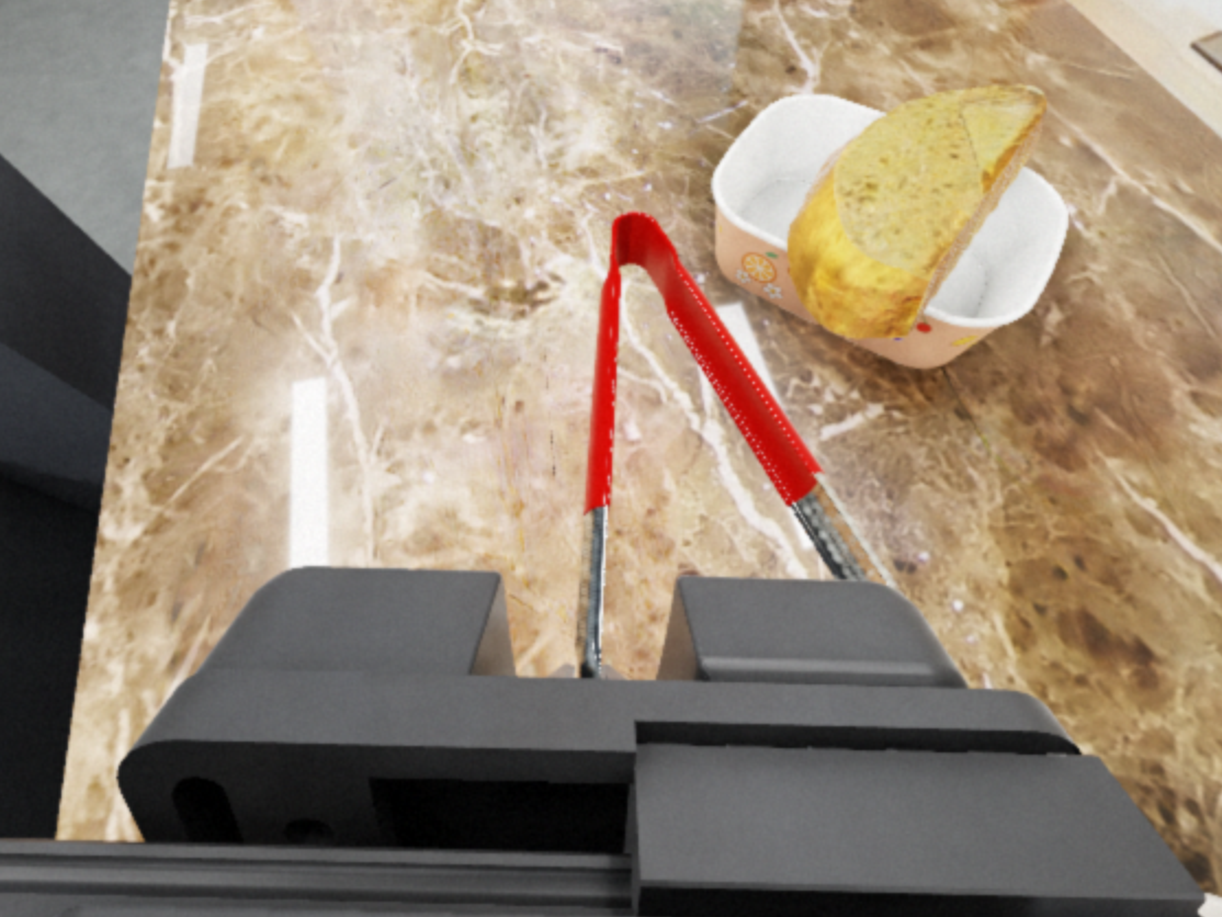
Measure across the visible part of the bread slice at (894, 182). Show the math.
Actual size ≈ 7.6 cm
Edges: (840, 145), (973, 237)
Size in pixels = √((973 - 840)² + (237 - 145)²) = 162 px
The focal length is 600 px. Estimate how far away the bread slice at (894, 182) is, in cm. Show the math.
Distance = focal length · actual size / size in pixels = 600 · 7.6 / 162 = 28.1 cm
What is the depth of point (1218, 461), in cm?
29.5
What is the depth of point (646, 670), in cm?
25.6
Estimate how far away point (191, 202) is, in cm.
39.3
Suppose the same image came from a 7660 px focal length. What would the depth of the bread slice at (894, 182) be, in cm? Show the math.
Distance = focal length · actual size / size in pixels = 7660 · 7.6 / 162 = 359.4 cm
